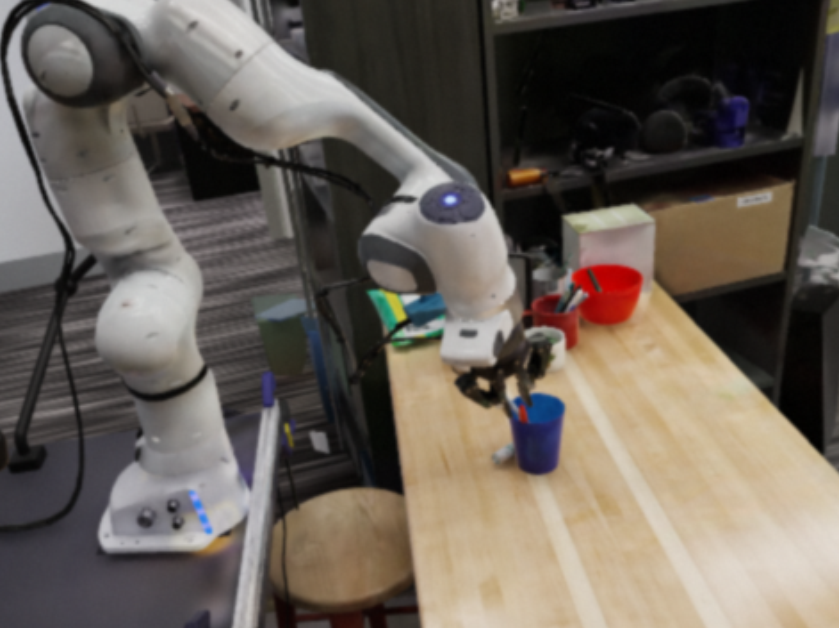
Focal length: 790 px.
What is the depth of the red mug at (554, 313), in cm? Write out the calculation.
Physical size ≈ 10.0 cm
Edges: (536, 300), (578, 331)
Size in pixels = √((578 − 536)² + (331 − 300)²) = 52 px
Depth = focal length × physical size ÷ size in pixels = 790 × 10.0 ÷ 52 = 151.9 cm
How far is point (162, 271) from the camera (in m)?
1.018
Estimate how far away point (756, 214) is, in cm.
217.1
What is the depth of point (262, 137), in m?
0.853
